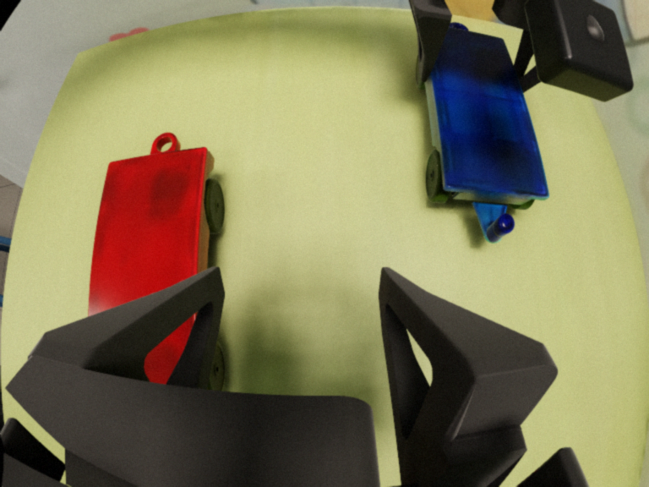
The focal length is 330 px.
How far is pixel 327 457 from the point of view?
3.7 centimetres

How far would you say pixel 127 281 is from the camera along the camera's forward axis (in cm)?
16.5

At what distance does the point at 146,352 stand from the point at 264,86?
241mm

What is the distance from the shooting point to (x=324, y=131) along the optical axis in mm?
238

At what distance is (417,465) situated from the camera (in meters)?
0.072

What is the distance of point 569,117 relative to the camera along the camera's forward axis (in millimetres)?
246

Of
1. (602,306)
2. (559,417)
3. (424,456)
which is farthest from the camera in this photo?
(602,306)

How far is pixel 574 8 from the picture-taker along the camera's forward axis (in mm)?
78

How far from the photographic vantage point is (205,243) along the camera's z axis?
18.3 centimetres

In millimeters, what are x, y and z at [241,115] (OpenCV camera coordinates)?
(-66, -102, 244)

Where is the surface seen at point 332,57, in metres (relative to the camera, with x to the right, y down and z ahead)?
(0.007, -0.165, 0.261)

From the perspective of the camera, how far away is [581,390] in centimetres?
18.1

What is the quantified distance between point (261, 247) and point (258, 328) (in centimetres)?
5.3

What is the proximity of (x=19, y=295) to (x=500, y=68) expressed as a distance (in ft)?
1.469

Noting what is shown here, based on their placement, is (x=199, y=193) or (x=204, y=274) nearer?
(x=204, y=274)

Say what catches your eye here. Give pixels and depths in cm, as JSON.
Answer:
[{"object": "blue toy carriage", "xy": [485, 112], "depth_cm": 19.1}]

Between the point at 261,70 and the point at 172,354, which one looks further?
the point at 261,70

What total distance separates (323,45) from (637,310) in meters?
0.374
